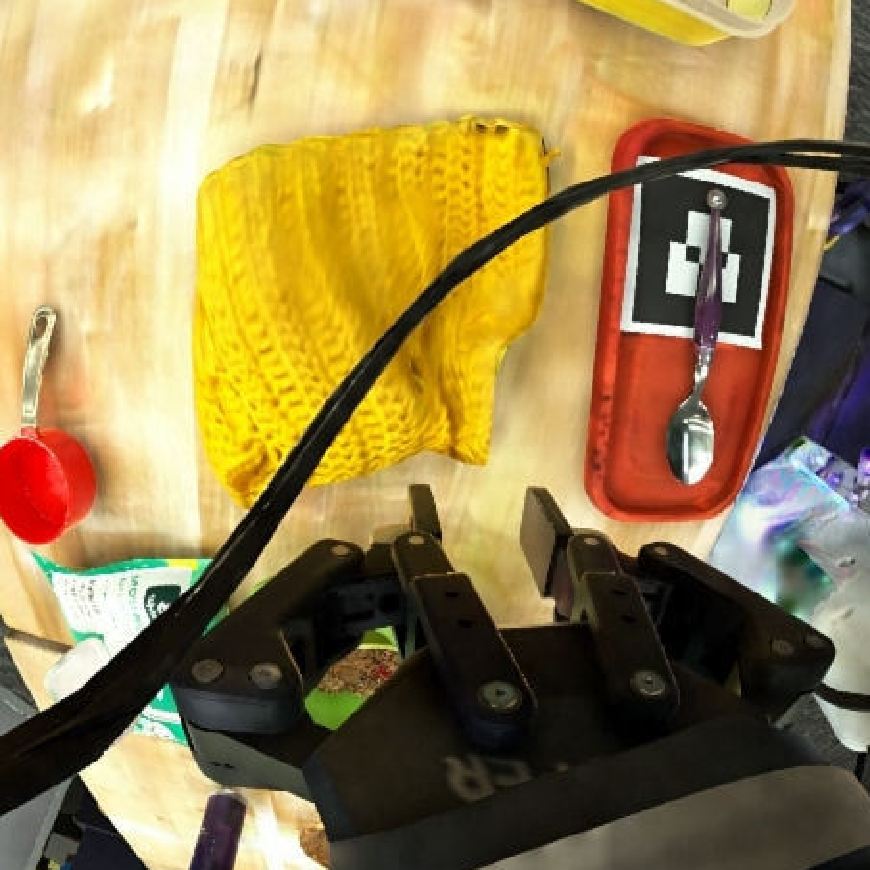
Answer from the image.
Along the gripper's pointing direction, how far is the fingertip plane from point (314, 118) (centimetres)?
Approx. 10.7 centimetres
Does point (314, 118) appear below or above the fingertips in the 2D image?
Above
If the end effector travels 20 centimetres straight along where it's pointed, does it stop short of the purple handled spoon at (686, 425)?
No
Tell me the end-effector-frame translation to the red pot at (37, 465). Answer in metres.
0.274 metres to the left / 0.027 metres down / 0.129 metres forward
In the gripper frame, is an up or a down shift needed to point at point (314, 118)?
Up
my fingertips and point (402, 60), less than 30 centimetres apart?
Yes
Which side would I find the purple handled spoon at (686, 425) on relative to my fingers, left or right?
Right
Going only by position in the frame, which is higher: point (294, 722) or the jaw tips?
The jaw tips
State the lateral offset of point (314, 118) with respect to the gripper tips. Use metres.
0.066 metres to the left
